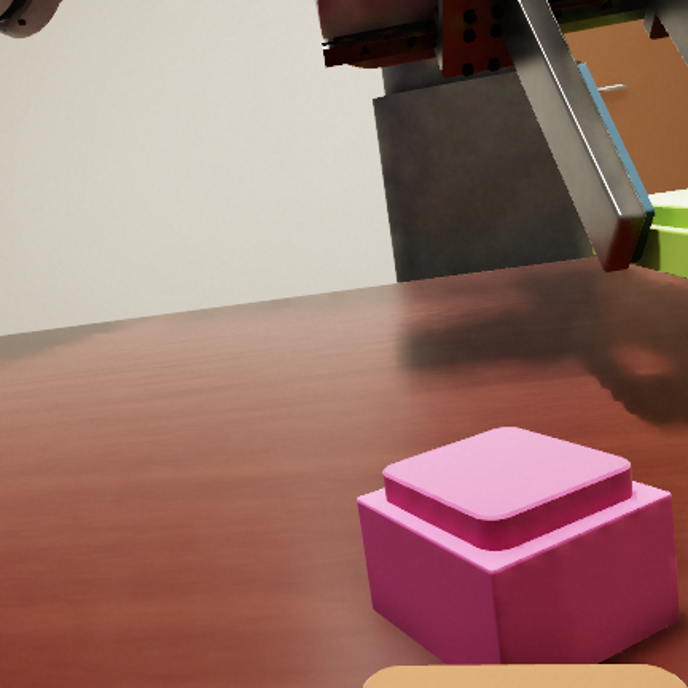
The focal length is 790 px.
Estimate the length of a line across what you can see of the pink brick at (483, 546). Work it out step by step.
Physical span ≈ 4.3 cm
Edges: (363, 548), (675, 543)
Span in the image = sqrt((675 - 363)^2 + (548 - 543)^2) = 312 px
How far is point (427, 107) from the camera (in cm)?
53.4
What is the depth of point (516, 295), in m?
0.383
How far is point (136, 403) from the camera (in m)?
0.289
